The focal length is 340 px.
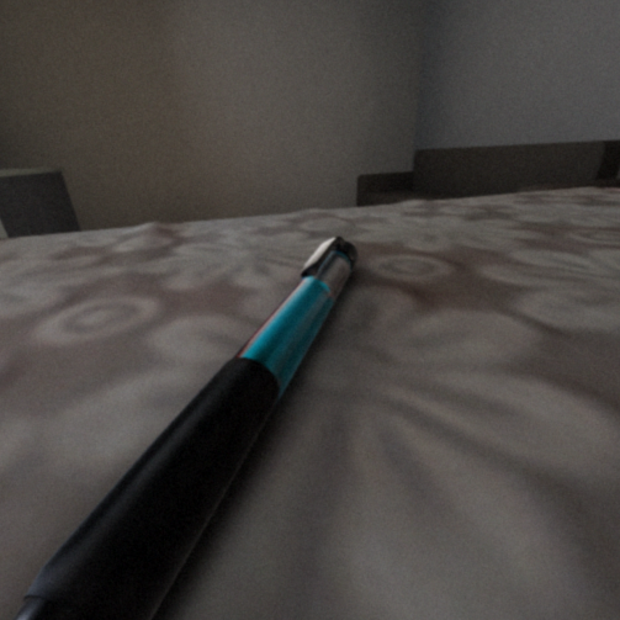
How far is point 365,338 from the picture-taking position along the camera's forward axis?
7.7 centimetres

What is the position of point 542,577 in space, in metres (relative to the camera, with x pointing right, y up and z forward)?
(0.023, -0.026, 0.032)

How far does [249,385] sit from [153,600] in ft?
0.080

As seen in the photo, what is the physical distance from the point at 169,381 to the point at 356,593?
47mm

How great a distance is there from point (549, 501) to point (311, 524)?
0.028 meters

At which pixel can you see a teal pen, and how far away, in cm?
[282, 335], 5.9 cm

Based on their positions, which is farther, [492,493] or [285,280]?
[285,280]

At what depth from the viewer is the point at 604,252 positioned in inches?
5.21

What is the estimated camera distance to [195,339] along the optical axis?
0.259ft

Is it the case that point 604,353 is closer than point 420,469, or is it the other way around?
point 420,469

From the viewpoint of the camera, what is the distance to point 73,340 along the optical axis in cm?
8.0

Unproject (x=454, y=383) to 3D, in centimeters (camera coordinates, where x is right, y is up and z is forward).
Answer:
(2.6, -1.4, 6.0)

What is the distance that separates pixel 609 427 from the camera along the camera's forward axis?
0.162 ft

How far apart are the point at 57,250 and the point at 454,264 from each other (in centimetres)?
18.5

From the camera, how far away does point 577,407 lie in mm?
54

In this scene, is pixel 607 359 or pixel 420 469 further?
pixel 607 359

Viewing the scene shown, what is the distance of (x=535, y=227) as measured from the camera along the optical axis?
17.8cm

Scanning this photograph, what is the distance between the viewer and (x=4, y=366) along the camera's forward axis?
71 mm
